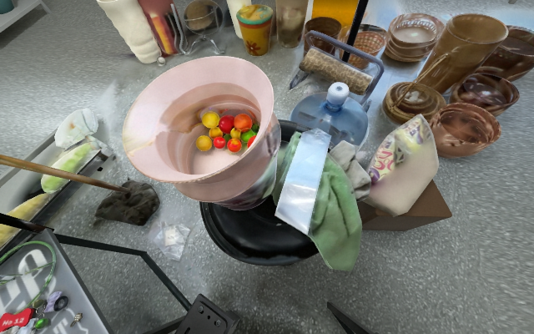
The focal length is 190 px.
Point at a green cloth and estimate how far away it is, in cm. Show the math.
Position in the image: (340, 212)
Edges: (328, 267), (347, 177)
Size in the image = √((347 - 328)² + (267 - 177)²) = 92 px
True size ≈ 15.9 cm
Distance from the camera = focal length · true size / size in the image = 190 · 15.9 / 92 = 32.8 cm
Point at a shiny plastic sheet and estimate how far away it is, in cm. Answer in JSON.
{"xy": [309, 152], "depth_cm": 36.4}
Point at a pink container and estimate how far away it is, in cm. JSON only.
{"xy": [210, 81], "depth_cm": 27.2}
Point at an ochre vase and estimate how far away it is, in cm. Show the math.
Position in the image: (255, 43)
Edges: (240, 30), (271, 30)
Size in the image = 271 - 240 = 31 px
True size ≈ 18.5 cm
Distance from the camera = focal length · true size / size in the image = 190 · 18.5 / 31 = 113.4 cm
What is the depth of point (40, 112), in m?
1.163
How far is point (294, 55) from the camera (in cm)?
127.2
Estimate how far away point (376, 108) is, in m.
1.028
